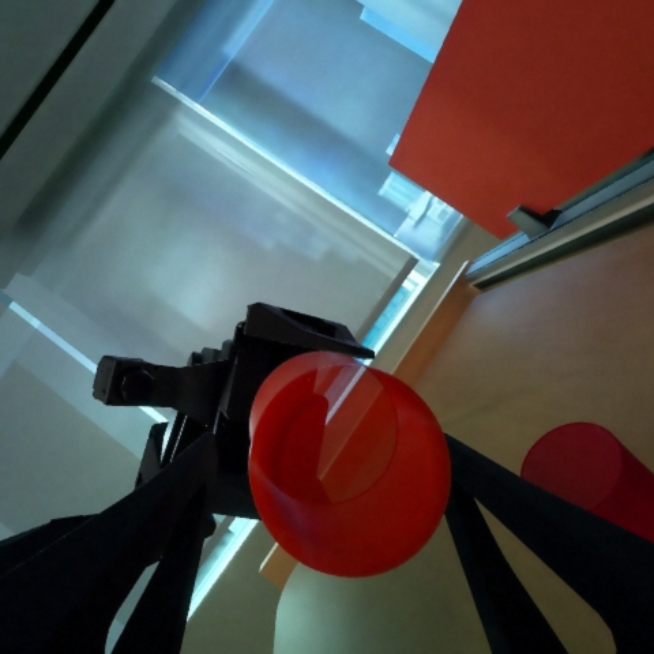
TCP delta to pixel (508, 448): 26.8 centimetres to the right, then 23.2 centimetres down, then 23.5 centimetres forward.
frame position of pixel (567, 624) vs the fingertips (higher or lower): Lower.
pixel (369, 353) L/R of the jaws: Right.
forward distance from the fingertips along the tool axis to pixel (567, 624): 5.1 centimetres.
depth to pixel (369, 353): 14.1 centimetres.
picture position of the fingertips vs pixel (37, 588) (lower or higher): Higher.
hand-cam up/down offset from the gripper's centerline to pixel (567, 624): 22.9 centimetres down.
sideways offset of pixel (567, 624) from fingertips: 20.1 centimetres to the right.
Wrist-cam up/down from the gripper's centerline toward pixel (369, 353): Up.
